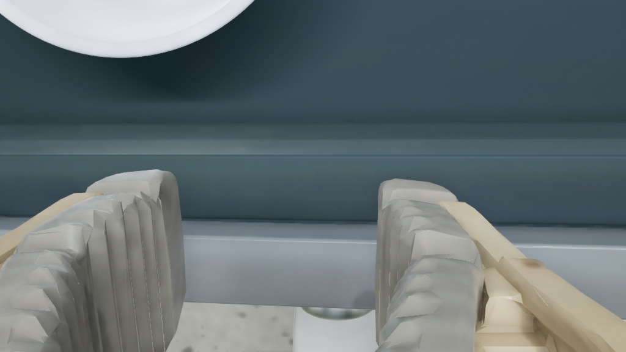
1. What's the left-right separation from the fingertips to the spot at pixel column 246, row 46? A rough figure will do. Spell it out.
left two centimetres
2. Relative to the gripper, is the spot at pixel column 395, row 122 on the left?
nope
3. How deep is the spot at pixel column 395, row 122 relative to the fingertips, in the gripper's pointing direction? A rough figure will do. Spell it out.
fourteen centimetres
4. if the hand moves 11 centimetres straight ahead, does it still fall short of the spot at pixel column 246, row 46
yep
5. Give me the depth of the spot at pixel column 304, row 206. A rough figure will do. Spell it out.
eighteen centimetres
